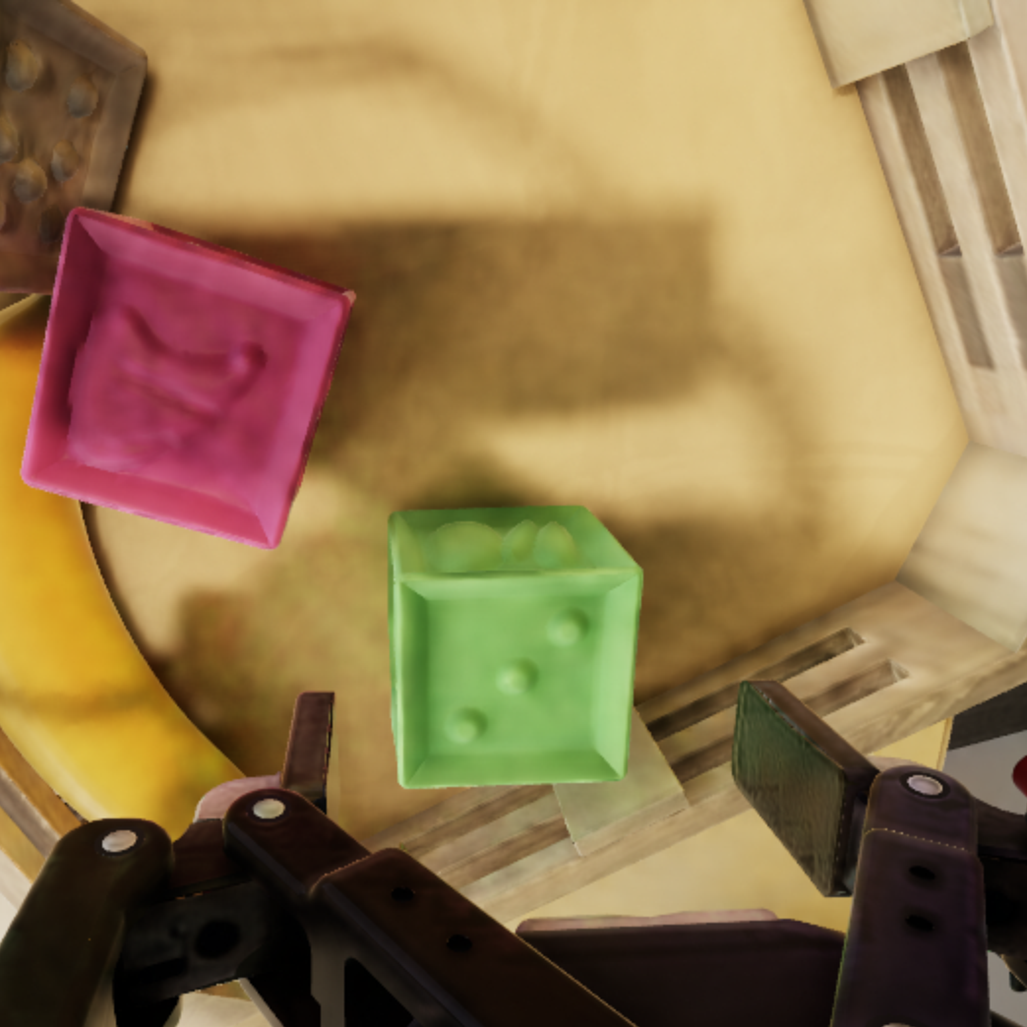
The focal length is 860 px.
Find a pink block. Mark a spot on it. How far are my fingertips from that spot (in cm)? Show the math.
Where the fingertips would meet: pixel (529, 717), depth ≈ 17.2 cm
Pink block: pixel (215, 380), depth ≈ 16.8 cm
Ahead = object depth - fingertip depth = 16.8 - 17.2 = -0.4 cm
Right of the fingertips ≈ -6.2 cm
Down from the fingertips ≈ -6.6 cm
Total distance = √(ahead² + right² + down²) = √((-0.4)² + (-6.2)² + (-6.6)²) = 9.1 cm
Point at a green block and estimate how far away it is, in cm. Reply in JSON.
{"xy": [545, 583], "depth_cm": 18.4}
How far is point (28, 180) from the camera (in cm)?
16.5
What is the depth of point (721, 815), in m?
0.211
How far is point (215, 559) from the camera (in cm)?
23.5
